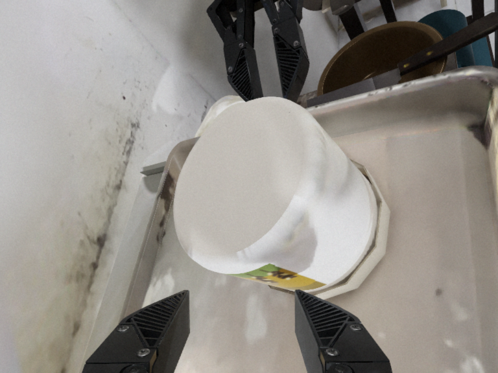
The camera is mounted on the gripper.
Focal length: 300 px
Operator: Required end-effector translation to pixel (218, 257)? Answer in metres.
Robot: 0.017 metres to the left / 0.027 metres up / 0.017 metres forward.
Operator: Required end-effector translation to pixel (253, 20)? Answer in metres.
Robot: 0.009 metres to the right / 0.249 metres up / 0.130 metres forward.
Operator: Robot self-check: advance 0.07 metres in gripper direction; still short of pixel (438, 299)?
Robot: No.
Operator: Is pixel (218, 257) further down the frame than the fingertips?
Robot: No.
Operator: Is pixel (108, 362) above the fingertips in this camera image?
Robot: No.
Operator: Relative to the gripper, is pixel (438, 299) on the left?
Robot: No.
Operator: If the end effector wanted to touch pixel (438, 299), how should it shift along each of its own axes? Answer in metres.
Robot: 0.156 metres to the right / 0.015 metres down / 0.049 metres forward.
